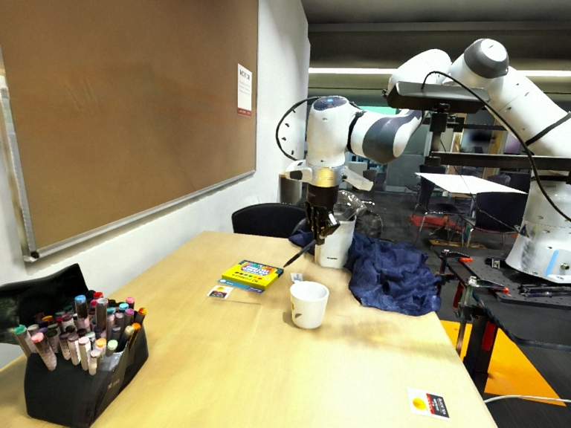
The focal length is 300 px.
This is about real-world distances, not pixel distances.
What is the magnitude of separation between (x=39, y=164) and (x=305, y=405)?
28.80 inches

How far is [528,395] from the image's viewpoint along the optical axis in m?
1.499

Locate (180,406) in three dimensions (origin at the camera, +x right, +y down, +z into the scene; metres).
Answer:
(-0.182, 0.332, 0.521)

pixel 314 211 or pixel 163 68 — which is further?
pixel 163 68

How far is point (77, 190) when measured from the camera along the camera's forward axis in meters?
0.752

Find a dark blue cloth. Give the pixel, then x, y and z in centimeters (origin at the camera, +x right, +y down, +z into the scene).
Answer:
[384, 270], at (28.8, 16.6, 87.9)

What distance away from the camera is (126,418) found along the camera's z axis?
1.618 feet

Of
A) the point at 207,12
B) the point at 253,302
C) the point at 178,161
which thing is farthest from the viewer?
the point at 207,12

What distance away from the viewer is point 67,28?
2.249ft

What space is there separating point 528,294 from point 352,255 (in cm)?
47.9

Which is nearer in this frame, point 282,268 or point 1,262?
point 1,262

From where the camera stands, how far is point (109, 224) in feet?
2.830

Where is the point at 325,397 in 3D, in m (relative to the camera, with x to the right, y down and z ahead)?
(0.073, 0.337, 0.553)

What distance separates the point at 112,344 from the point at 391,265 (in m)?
0.885

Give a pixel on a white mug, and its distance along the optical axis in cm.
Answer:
[312,313], 72.2 cm

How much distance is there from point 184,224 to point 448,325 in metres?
1.843

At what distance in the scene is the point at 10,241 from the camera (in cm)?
61.8

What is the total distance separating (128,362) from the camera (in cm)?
54.9

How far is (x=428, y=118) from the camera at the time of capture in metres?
1.308
